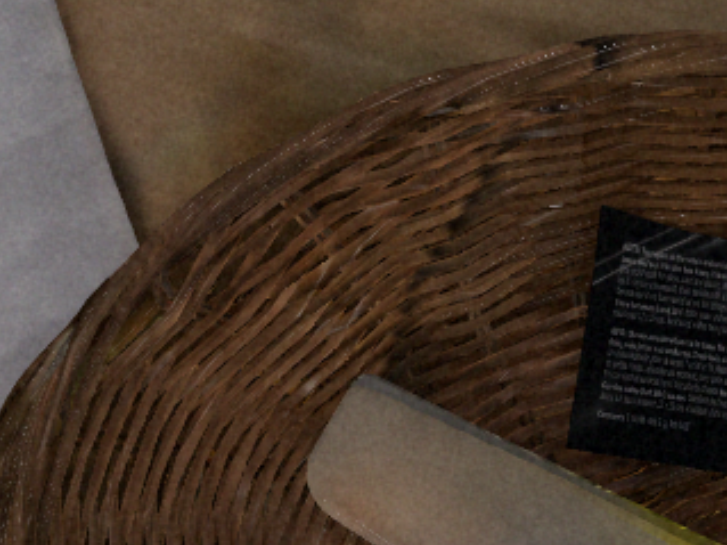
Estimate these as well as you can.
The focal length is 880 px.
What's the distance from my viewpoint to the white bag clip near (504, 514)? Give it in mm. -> 152
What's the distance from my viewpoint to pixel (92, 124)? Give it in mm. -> 199
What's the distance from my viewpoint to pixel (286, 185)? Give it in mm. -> 138
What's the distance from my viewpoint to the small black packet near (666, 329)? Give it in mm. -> 164
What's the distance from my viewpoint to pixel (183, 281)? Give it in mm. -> 144
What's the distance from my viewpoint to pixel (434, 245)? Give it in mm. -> 167
